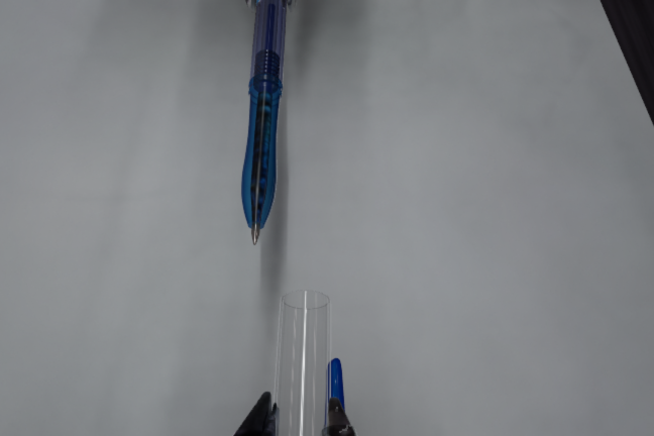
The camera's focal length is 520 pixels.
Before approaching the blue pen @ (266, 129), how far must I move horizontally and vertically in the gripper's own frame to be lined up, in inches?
Move the gripper 0.5 in left and 1.7 in up.
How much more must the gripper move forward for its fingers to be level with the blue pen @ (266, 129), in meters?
Roughly 0.064 m ahead of the tips.
